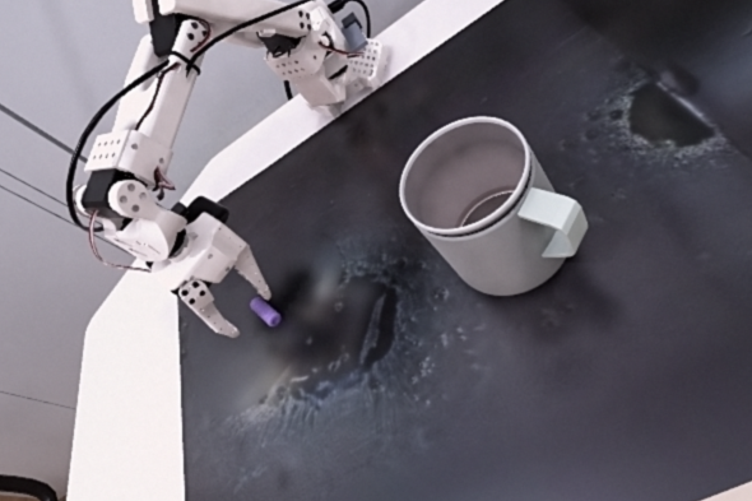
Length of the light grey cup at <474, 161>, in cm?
12.8 centimeters

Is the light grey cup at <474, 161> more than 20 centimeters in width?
No

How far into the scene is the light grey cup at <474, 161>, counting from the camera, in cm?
37.0 centimeters

